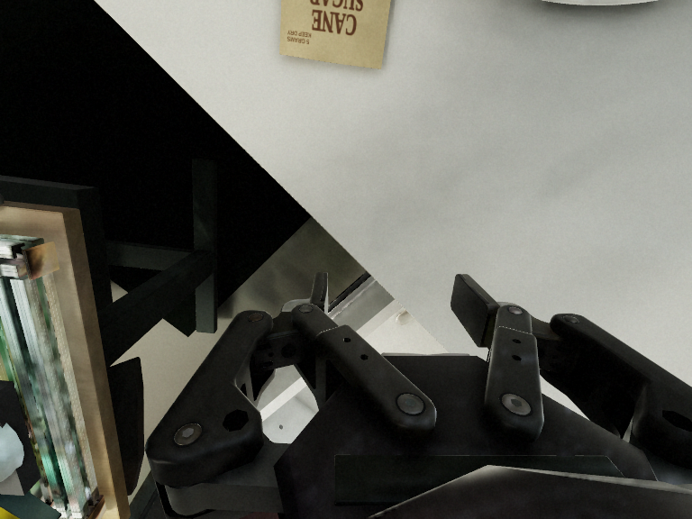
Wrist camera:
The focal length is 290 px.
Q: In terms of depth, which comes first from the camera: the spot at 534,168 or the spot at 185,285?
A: spot at 534,168
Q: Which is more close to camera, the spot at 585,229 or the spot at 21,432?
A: spot at 585,229
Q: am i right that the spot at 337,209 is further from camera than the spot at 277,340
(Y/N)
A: Y
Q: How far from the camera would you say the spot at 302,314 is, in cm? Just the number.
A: 11.1
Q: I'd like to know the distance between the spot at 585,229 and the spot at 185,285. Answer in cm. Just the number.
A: 91.4
